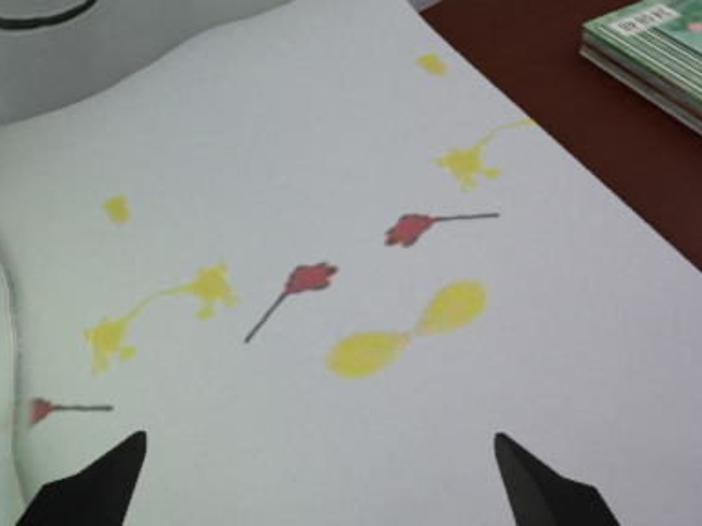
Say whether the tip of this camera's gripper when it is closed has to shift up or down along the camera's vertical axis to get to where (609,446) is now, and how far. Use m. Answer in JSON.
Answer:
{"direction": "down", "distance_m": 0.040}

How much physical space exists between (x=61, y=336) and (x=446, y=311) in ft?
0.780

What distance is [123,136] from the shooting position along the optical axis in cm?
47.4

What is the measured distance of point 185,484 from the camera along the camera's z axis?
31.0 cm

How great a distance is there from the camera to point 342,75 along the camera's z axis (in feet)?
1.579

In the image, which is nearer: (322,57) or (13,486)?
(13,486)

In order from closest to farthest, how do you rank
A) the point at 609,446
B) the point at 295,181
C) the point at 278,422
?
1. the point at 609,446
2. the point at 278,422
3. the point at 295,181

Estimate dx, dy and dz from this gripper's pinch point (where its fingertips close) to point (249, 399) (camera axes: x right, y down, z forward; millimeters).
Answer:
(-45, 29, 155)

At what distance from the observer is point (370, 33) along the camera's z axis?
50.2 centimetres

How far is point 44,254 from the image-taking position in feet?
1.418

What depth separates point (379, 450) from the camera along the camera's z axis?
307 mm

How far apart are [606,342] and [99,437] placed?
0.885 ft

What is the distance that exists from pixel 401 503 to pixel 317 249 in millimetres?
160

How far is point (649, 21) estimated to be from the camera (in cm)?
46.5

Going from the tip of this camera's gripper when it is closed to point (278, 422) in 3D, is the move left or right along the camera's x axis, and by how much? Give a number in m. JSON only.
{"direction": "left", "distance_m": 0.028}

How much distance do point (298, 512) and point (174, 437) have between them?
8.0 cm

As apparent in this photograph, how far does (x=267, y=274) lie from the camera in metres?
0.382

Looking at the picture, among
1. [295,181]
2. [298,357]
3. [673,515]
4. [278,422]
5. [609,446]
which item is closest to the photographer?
[673,515]

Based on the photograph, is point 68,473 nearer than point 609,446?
No

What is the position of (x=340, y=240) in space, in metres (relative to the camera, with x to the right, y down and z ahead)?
(-0.006, -0.014, 0.390)

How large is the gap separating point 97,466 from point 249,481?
174 millimetres

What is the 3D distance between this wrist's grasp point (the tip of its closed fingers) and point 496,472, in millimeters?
148

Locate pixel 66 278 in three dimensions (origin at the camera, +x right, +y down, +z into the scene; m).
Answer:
(-0.192, 0.010, 0.418)

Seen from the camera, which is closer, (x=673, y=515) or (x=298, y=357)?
(x=673, y=515)

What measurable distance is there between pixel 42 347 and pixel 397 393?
0.224 metres

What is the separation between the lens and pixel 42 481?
12.78 inches

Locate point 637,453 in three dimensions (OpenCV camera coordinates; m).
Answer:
(0.129, 0.086, 0.290)
